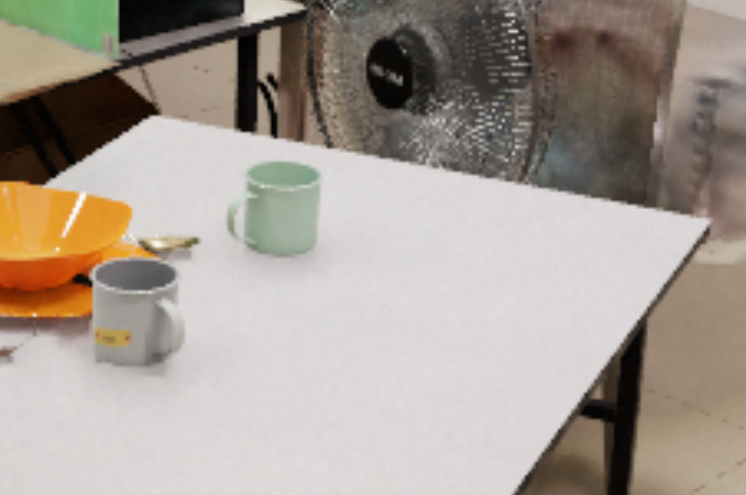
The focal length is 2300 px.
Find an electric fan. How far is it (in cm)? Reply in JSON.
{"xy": [387, 41], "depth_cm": 319.3}
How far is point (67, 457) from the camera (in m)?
2.077
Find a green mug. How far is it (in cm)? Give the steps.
Location: (275, 212)
Endpoints: (229, 204), (320, 212)
Apparent size = √((320 - 229)² + (212 - 204)²) = 91 px
Real size ≈ 10.3 cm
Depth = focal length · real size / apparent size = 2300 · 10.3 / 91 = 260.3 cm
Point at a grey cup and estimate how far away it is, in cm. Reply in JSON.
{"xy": [127, 315], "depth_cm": 223.7}
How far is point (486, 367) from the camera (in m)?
2.327
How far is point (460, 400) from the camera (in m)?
2.252
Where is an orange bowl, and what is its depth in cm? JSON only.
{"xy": [80, 226], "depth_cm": 248.0}
